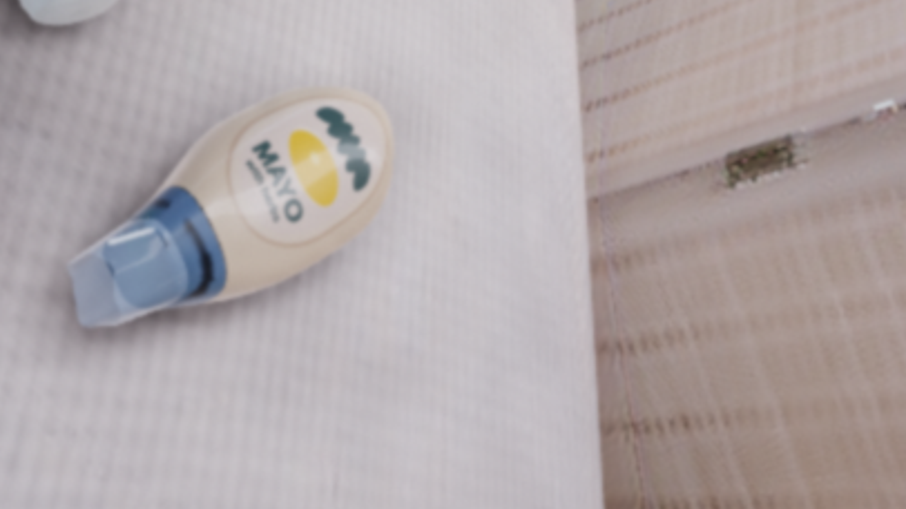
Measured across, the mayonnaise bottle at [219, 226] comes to 6.4 centimeters.
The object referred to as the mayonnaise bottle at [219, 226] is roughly 14.2 centimeters long.
